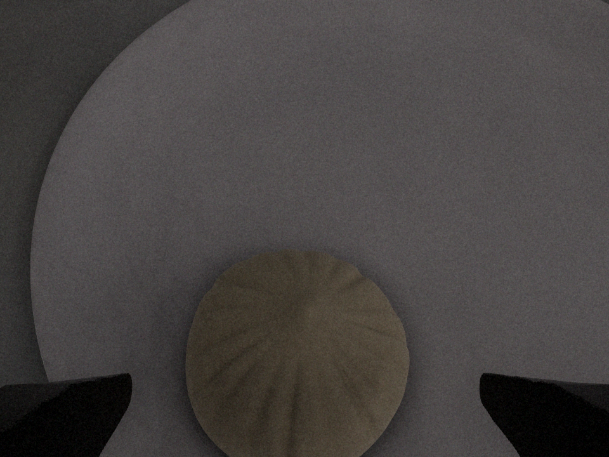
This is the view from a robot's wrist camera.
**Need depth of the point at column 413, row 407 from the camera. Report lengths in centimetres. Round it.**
Approximately 19 centimetres

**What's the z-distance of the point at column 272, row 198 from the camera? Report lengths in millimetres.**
Approximately 229 millimetres

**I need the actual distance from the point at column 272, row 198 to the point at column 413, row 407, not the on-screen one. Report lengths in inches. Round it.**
Approximately 4 inches

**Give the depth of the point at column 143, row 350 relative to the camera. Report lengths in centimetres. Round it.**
Approximately 19 centimetres

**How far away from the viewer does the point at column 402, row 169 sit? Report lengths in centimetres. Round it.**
Approximately 24 centimetres

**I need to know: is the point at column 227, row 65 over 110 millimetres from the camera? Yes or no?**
Yes

